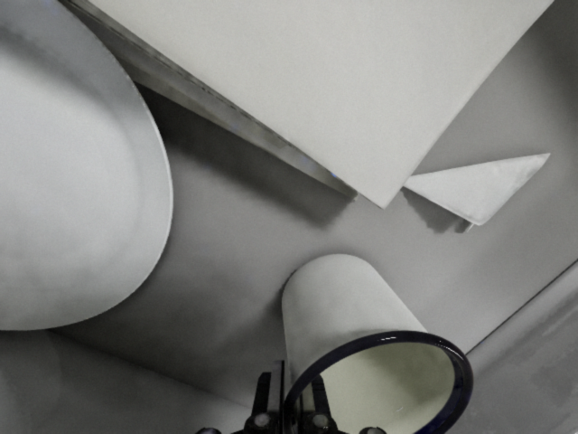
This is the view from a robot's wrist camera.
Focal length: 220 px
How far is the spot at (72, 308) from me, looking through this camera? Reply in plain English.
It's about 5.6in away.
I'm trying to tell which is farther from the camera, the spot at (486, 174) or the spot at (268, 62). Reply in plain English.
The farther one is the spot at (486, 174).
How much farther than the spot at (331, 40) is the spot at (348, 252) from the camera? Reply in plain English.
Around 3.3in deeper.
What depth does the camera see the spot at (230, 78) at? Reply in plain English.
Close to 3.3in.
